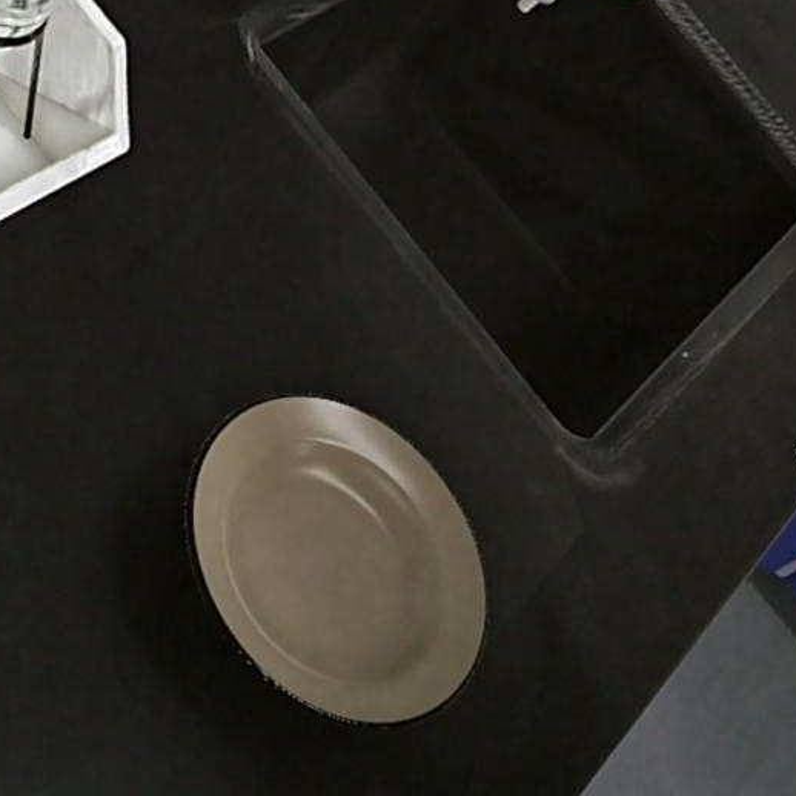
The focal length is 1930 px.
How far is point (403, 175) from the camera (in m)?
2.05
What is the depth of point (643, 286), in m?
2.04
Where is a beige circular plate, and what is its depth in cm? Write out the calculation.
Location: (343, 517)
Opposite edges: (227, 416), (445, 706)
Size in pixels = √((445 − 227)² + (706 − 416)²) = 363 px
Physical size ≈ 22.8 cm
Depth = focal length × physical size ÷ size in pixels = 1930 × 22.8 ÷ 363 = 121.2 cm
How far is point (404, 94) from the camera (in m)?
2.11
